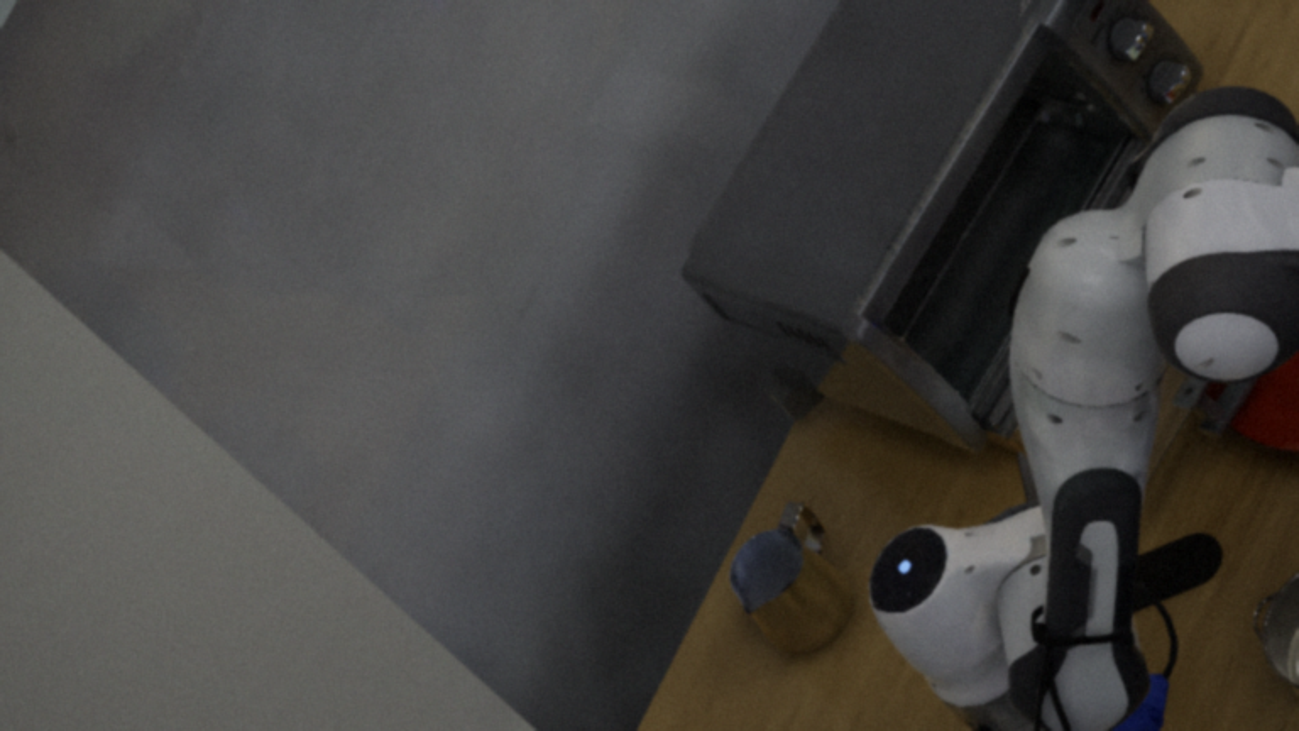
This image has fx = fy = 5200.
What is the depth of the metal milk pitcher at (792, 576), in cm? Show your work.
Physical size ≈ 10.8 cm
Endpoints: (754, 534), (842, 631)
Size in the image = √((842 − 754)² + (631 − 534)²) = 131 px
Distance = focal length × physical size / size in the image = 5200 × 10.8 / 131 = 428.7 cm
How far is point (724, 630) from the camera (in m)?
4.37
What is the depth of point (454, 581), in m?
4.46
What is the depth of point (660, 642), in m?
4.68
